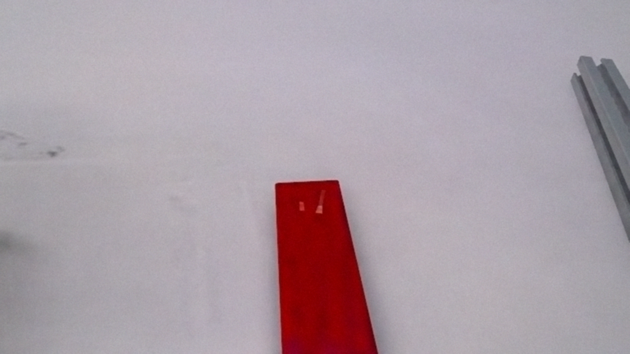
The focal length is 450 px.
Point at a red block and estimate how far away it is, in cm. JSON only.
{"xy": [328, 315], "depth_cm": 14.7}
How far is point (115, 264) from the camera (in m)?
0.182
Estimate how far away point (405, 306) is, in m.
0.169
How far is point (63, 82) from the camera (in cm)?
31.0
